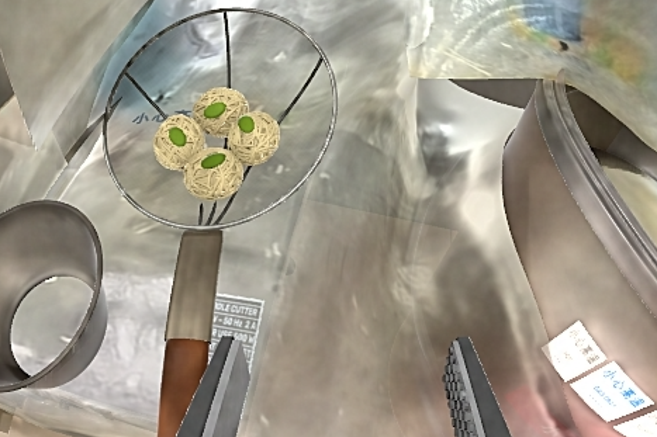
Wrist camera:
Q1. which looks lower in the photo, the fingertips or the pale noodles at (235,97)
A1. the fingertips

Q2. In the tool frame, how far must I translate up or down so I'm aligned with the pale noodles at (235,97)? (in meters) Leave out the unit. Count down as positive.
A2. -0.053

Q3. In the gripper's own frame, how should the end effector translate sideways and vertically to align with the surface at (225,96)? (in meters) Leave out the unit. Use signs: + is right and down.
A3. (-0.122, -0.056)

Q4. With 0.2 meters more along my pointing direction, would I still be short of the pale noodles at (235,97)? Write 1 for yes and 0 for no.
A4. 1

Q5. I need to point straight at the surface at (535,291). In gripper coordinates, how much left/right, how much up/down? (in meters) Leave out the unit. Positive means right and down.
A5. (0.173, 0.101)

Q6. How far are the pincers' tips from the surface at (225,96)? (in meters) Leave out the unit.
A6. 0.303

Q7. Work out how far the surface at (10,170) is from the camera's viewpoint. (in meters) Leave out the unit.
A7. 0.254

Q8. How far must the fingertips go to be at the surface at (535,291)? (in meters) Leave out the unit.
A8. 0.258

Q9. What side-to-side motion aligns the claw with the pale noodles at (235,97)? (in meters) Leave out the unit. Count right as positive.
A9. -0.113

